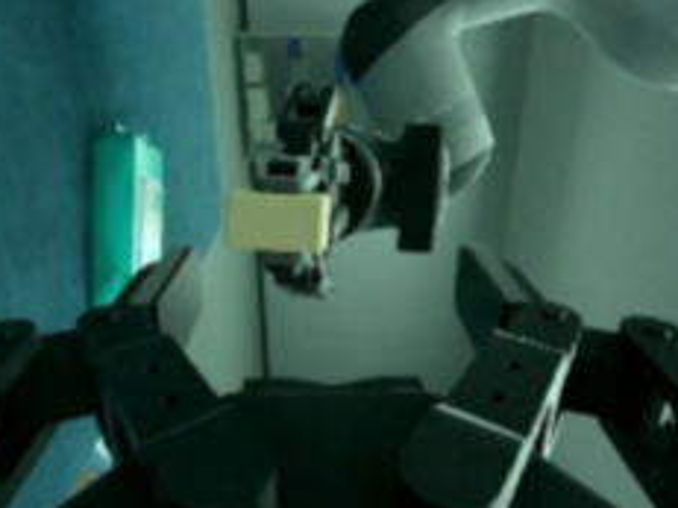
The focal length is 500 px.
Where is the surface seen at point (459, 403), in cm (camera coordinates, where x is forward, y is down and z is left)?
(7.3, 2.1, -1.7)

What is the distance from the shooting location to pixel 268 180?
8.18 inches

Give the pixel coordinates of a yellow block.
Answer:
[286, 218]

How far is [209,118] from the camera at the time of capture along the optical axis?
0.925 metres

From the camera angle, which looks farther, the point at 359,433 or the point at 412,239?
the point at 412,239

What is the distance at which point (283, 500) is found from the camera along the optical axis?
0.209ft

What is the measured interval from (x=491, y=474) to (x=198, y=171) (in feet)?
2.780

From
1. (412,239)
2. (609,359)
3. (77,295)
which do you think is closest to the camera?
(609,359)

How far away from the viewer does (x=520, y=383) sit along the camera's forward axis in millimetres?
77

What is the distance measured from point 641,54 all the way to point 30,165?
0.495 meters

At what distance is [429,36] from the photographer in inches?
15.75

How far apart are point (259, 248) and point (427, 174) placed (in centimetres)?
17.3

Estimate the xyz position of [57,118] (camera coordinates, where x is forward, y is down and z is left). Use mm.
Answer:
(412, -115, 237)

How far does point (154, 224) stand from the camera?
51.2 centimetres

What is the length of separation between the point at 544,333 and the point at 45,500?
45.1 cm

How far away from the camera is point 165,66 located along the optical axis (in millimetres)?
678

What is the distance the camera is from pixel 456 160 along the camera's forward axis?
0.417 meters

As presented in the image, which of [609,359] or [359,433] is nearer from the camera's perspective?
[359,433]
